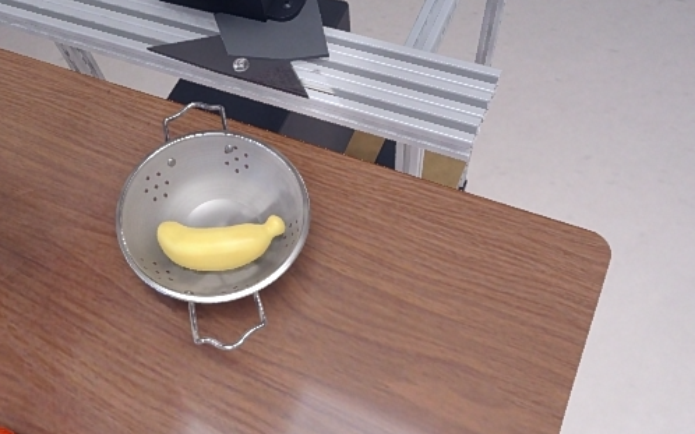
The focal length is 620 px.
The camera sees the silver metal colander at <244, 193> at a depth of 357 mm.
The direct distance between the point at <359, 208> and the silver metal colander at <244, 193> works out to 67 mm.
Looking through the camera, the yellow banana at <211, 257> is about 322 mm away.
